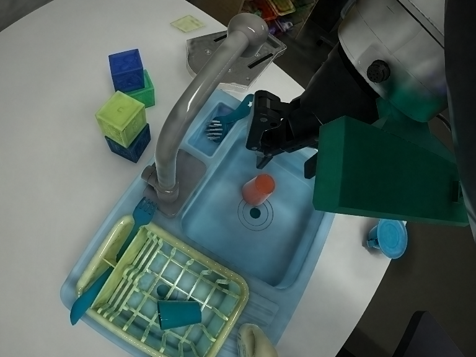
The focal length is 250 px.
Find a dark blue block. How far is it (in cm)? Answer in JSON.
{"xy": [140, 142], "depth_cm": 37.4}
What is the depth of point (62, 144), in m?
0.371
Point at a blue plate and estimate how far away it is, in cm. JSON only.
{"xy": [388, 236], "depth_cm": 43.4}
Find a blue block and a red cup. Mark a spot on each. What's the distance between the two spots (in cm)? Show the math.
Blue block: at (132, 68), depth ≈ 34.5 cm
Red cup: at (256, 193), depth ≈ 34.8 cm
Offset across the image ≈ 27.9 cm
Depth offset = 34.8 - 34.5 = 0.3 cm
Total distance = √(offset across the image² + depth offset²) = √(27.9² + 0.3²) = 27.9 cm
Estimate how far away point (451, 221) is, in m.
0.108
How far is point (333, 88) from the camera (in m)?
0.141
